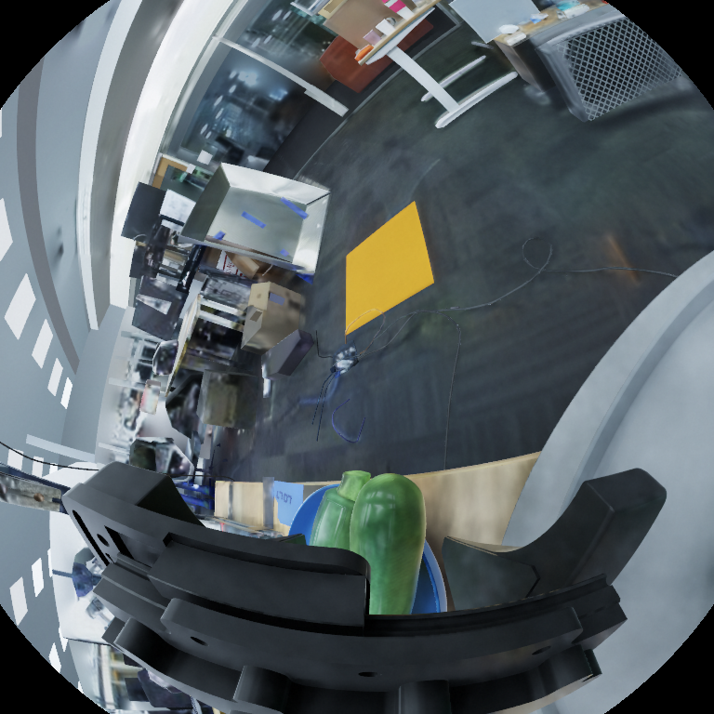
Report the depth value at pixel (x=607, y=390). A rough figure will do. 0.11 m
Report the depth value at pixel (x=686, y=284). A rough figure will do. 0.08 m
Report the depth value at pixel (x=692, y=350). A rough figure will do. 0.08 m
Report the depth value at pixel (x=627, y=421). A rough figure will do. 0.10 m
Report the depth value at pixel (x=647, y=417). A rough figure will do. 0.09 m
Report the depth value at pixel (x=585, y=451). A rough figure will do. 0.11 m
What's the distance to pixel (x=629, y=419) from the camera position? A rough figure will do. 0.10 m
